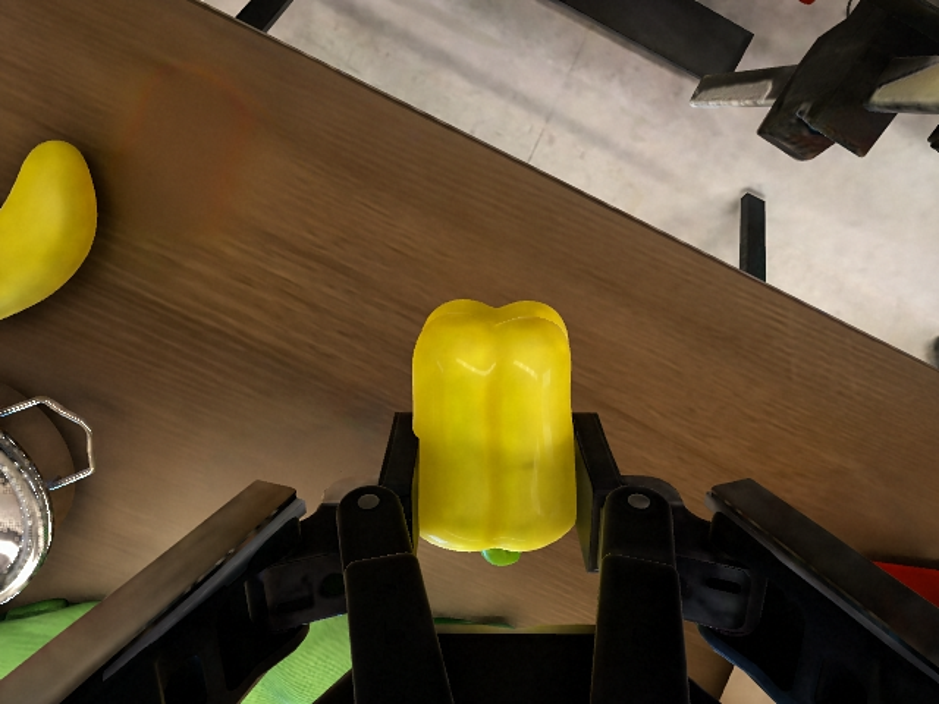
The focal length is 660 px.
**Question:** I want to know the distance between the gripper fingertips and the toy banana @ [40, 198]. (in inches)
**Answer:** 6.7 inches

**Question:** State the distance between the gripper fingertips and the silver pot @ [33, 451]. (in inches)
**Answer:** 7.6 inches

